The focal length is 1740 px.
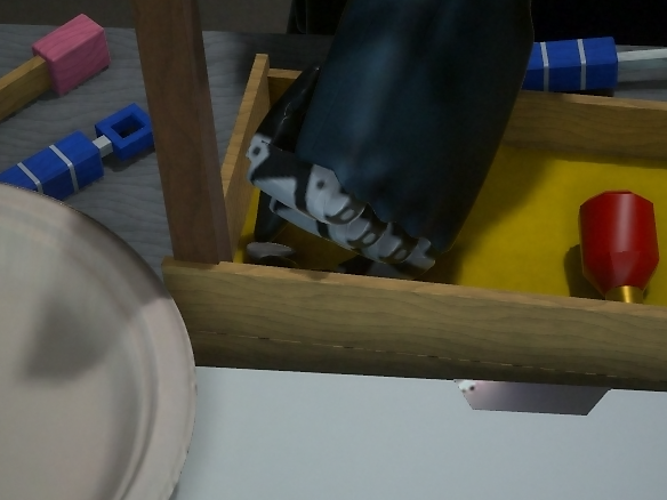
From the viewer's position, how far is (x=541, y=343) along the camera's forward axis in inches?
23.38

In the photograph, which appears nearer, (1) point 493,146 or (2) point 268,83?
(1) point 493,146

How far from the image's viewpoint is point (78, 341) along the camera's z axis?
23.66 inches

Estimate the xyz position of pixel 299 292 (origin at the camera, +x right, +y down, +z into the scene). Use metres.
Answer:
(-0.012, 0.015, 0.597)

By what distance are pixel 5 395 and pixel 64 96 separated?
0.738 ft

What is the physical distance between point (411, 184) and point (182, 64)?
10.2 centimetres

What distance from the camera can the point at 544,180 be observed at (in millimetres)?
715

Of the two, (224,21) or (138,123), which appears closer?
(138,123)

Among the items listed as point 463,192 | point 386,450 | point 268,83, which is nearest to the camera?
point 386,450

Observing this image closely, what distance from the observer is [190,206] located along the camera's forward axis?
57.8 centimetres

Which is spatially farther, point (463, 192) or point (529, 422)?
point (463, 192)

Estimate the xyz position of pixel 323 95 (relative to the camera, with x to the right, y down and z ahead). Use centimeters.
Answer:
(-0.3, -5.2, 58.4)

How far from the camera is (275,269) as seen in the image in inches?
23.43

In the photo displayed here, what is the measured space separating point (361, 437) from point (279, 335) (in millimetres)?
62

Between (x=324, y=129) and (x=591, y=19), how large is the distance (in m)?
0.536

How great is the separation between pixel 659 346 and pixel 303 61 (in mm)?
265

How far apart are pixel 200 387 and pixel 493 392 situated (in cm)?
9.9

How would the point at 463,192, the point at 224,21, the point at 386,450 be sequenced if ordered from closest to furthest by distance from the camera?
the point at 386,450 → the point at 463,192 → the point at 224,21

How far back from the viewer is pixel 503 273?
682mm

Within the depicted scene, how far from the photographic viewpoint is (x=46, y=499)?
55.8 cm

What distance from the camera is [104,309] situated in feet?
1.963

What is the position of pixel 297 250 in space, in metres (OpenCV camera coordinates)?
(-0.014, 0.000, 0.695)

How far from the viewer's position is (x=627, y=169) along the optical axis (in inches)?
28.25
